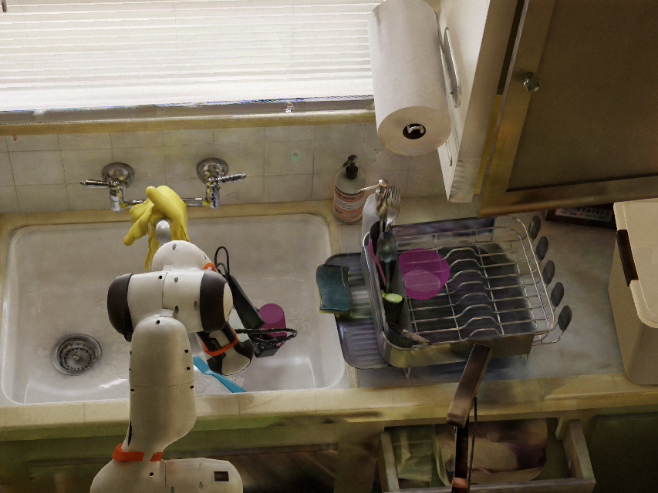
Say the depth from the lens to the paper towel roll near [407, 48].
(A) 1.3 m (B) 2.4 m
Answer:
(B)
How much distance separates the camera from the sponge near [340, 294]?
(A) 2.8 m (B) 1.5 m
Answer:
(A)
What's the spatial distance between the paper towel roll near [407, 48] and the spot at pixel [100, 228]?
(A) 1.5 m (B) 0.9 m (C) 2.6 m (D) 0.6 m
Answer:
(B)
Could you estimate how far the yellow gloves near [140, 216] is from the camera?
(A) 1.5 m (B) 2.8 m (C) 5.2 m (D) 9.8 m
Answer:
(B)
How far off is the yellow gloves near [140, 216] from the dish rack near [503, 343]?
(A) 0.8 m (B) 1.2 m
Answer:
(A)
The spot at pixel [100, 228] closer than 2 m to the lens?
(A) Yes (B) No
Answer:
(B)
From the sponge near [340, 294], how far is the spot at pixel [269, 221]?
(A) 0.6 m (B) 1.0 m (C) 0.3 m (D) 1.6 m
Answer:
(C)
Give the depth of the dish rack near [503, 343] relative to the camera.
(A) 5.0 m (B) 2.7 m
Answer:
(B)
